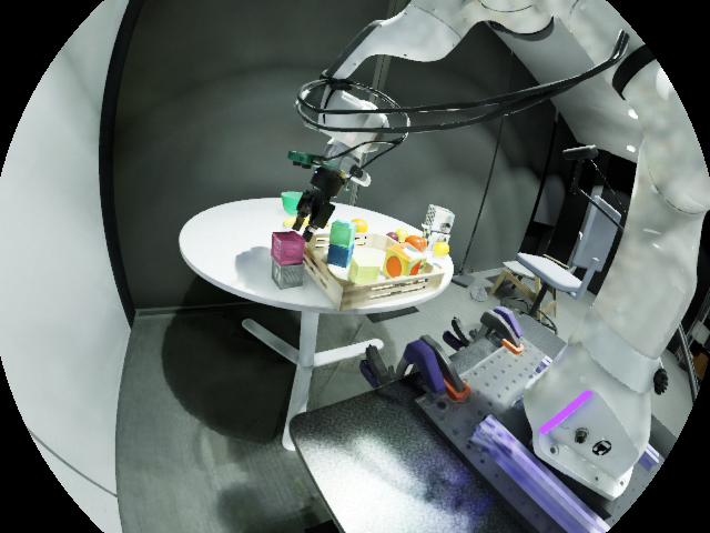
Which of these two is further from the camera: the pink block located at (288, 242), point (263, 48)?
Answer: Point (263, 48).
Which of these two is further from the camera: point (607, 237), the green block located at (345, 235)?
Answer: Point (607, 237).
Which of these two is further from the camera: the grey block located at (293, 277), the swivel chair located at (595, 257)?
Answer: The swivel chair.
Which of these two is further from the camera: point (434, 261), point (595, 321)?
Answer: Point (434, 261).
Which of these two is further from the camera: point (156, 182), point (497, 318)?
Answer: Point (156, 182).
